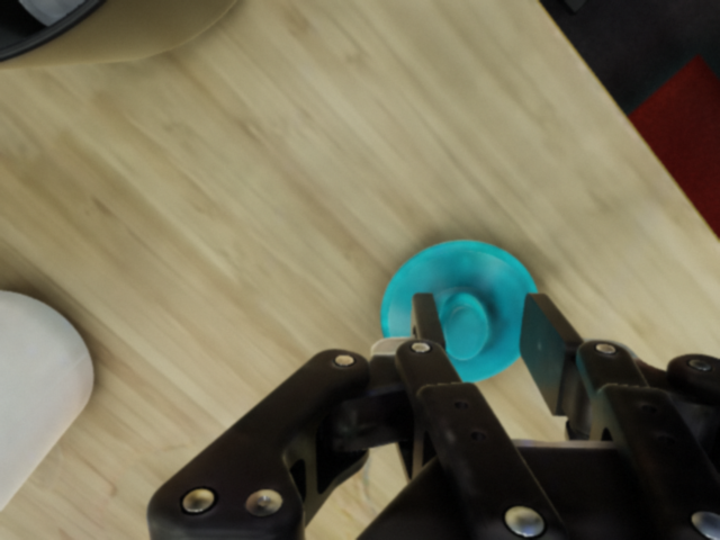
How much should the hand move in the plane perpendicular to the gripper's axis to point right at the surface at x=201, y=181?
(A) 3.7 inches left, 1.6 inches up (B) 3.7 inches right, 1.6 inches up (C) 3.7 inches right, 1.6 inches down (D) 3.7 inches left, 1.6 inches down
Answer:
A
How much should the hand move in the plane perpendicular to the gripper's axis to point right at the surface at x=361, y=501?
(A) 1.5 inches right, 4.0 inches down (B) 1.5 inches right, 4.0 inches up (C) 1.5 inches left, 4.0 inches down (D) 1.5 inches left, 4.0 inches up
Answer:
C
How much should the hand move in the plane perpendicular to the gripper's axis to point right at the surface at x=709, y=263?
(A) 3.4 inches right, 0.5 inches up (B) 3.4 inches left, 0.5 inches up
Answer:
A
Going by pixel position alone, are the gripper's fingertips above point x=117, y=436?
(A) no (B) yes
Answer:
B
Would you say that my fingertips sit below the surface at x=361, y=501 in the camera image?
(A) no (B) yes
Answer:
A
